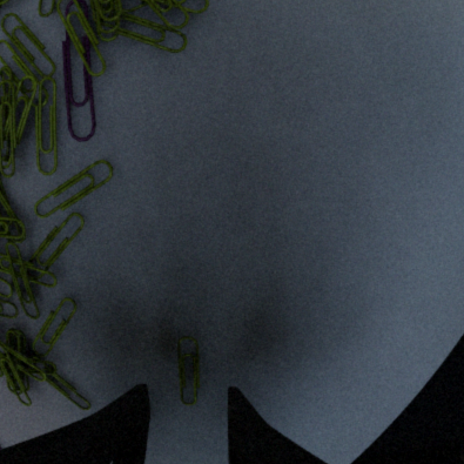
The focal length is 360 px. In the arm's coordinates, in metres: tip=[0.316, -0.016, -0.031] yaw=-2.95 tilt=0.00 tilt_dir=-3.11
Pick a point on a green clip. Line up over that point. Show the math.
Green clip: pixel (195, 394)
Spot straight below the gripper: (191, 374)
Gap right in the picture ≈ 0.002 m
Gap up in the picture ≈ -0.007 m
Picture right, in the arm's axes = (cos(yaw), sin(yaw)) = (cos(-2.95), sin(-2.95)) = (-0.982, -0.190)
Picture up, in the arm's axes = (-sin(yaw), cos(yaw)) = (0.190, -0.982)
Move = gap right × picture right + gap up × picture up = 0.002 × (-0.982, -0.190) + (-0.007) × (0.190, -0.982) = (-0.003, 0.006) m
Target = tip + move = (0.316, -0.016) + (-0.003, 0.006) = (0.313, -0.010) m
Length of the move = √((-0.003)² + 0.006²) = 0.007 m
Lined up already (within 0.02 m)? 0.007 < 0.02, so yes
